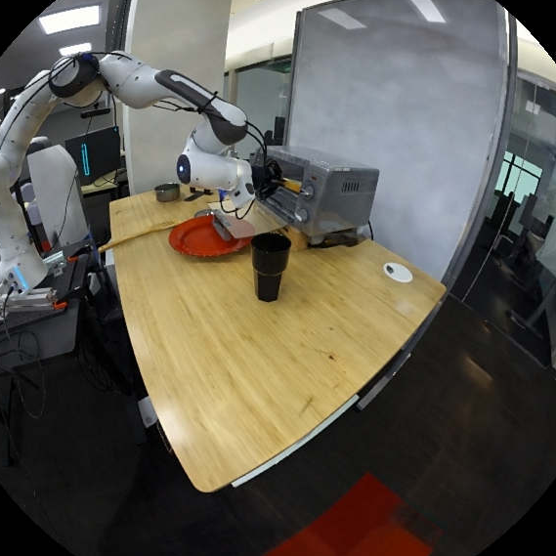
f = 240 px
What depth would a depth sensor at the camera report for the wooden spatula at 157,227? 712 mm, roughly.
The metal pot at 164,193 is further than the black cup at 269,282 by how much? Depth difference is 429 mm.
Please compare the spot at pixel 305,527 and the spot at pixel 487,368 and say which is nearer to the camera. Closer: the spot at pixel 305,527
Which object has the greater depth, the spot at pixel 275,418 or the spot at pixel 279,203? It's the spot at pixel 279,203.
